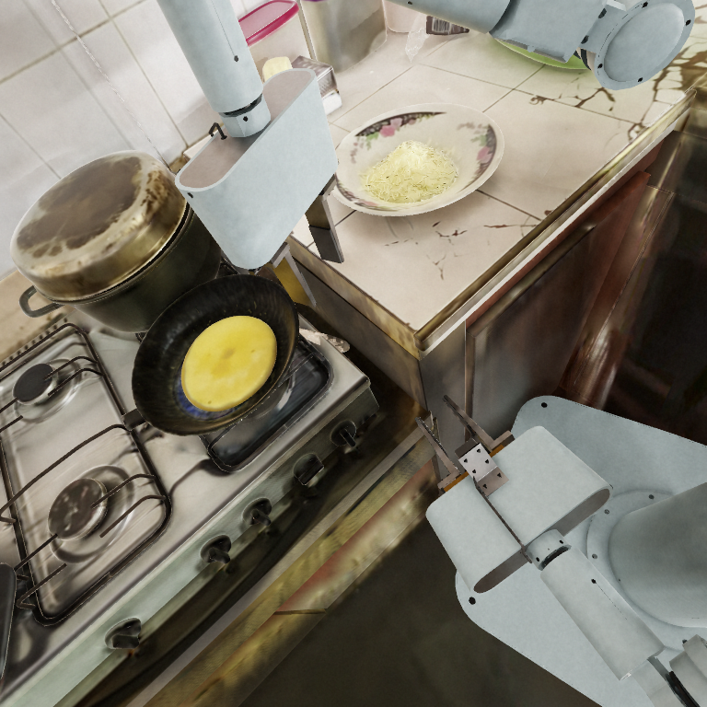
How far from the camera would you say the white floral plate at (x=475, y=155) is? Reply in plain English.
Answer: Roughly 512mm from the viewpoint.
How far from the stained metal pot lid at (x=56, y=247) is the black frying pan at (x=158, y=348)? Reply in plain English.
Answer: approx 167mm
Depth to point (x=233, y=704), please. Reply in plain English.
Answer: 919mm.
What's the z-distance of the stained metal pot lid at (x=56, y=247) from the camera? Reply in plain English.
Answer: It's roughly 491mm from the lens.
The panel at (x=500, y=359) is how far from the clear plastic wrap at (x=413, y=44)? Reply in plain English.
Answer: About 577mm, straight-line.
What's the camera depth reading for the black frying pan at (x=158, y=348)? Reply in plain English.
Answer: Looks like 552mm.
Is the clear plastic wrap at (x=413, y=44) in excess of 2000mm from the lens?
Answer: Nope.
